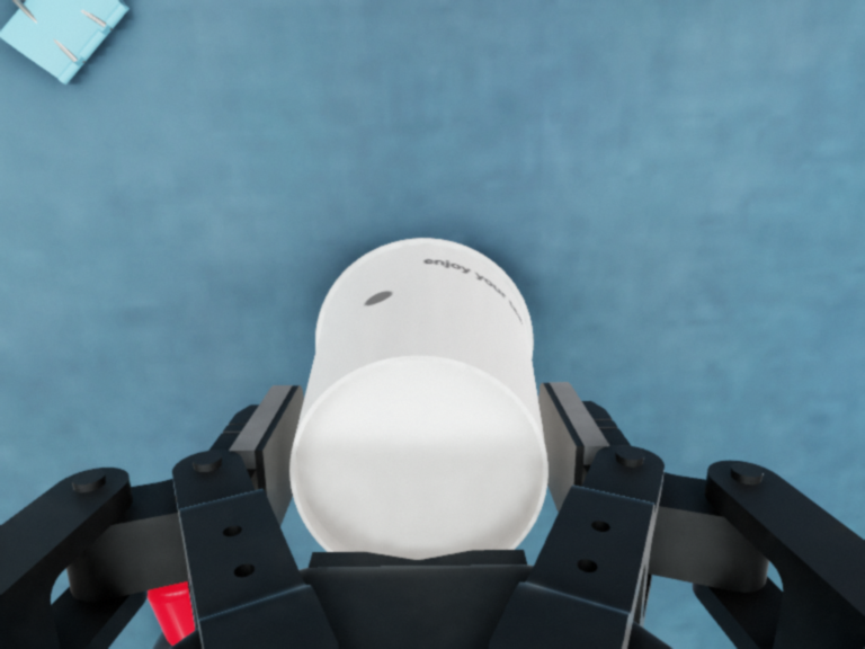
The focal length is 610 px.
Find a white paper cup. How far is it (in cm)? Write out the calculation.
Pixel: (454, 349)
Opposite edges: (300, 411), (535, 386)
Size in pixels = √((535 - 300)² + (411 - 386)²) = 236 px
True size ≈ 5.1 cm
Distance = focal length × true size / size in pixels = 610 × 5.1 / 236 = 13.2 cm
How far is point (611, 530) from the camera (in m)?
0.082
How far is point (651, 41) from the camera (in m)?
0.201
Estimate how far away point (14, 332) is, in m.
0.226
